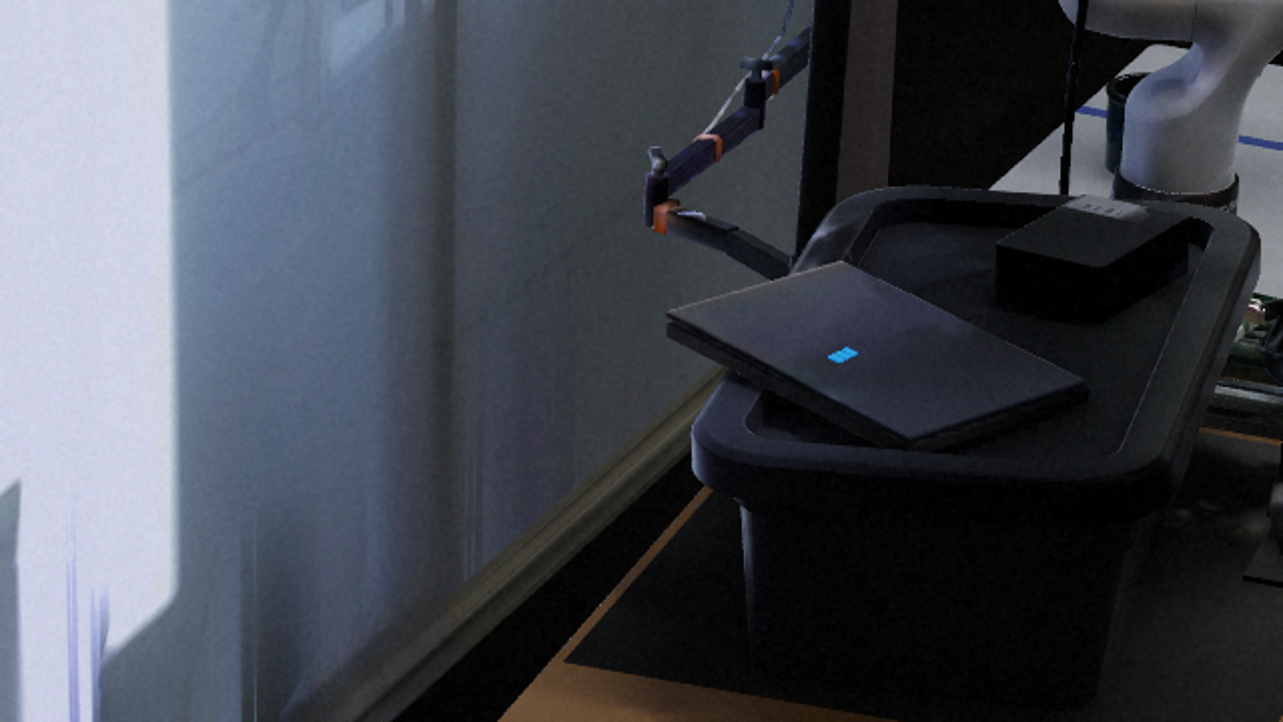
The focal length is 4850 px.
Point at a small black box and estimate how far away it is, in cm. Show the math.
Location: (1083, 267)
Edge pixels: (1000, 238), (1178, 277)
Size in the image = √((1178 − 1000)² + (277 − 238)²) = 182 px
Actual size ≈ 16.9 cm
Distance = focal length × actual size ÷ size in the image = 4850 × 16.9 ÷ 182 = 450.4 cm
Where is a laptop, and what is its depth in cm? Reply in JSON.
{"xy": [822, 329], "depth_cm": 413.6}
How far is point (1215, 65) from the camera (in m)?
4.551
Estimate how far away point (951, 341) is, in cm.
412.8
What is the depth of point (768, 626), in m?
4.043
